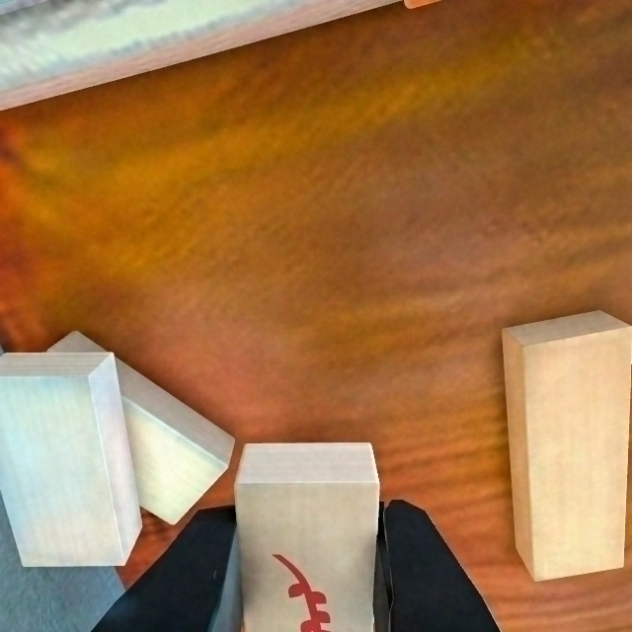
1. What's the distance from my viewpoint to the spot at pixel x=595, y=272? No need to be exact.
about 13 centimeters
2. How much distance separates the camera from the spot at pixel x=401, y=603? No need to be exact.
about 7 centimeters
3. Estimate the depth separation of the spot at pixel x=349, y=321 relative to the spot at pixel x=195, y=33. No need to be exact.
about 5 centimeters
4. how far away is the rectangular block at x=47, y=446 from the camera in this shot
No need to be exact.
about 11 centimeters
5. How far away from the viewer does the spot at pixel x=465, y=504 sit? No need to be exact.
about 16 centimeters
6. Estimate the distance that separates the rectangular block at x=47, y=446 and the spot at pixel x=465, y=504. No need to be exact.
about 14 centimeters
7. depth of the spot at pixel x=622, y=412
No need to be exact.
about 13 centimeters
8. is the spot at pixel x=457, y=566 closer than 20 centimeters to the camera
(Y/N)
Y
